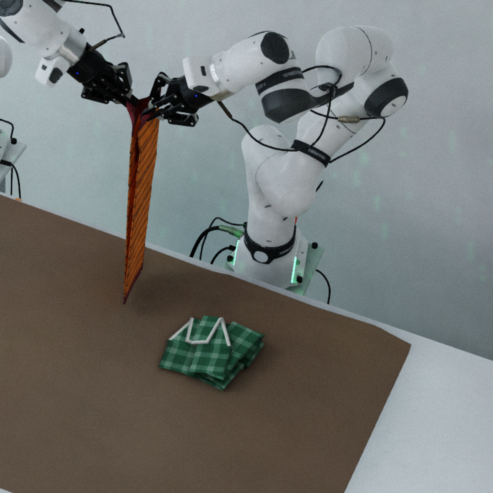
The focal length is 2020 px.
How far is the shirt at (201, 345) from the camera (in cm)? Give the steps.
Physical span ≈ 18.9 cm
Opposite edges: (172, 335), (250, 364)
Apparent span = sqrt((250 - 172)^2 + (364 - 335)^2) = 83 px
Depth = focal length * physical span / apparent span = 2020 * 18.9 / 83 = 460.0 cm
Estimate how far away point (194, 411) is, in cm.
438.8
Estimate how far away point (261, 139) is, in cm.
461.1
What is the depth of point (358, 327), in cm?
461.8
